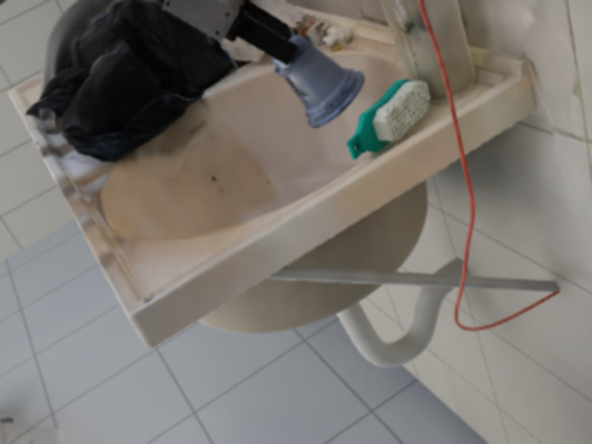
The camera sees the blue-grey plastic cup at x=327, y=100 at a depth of 3.4 feet.
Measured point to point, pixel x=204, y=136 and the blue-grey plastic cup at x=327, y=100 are 1.0 feet apart.
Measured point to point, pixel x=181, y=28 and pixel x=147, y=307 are 2.1 feet apart.
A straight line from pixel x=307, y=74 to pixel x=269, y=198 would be 1.1 feet long.
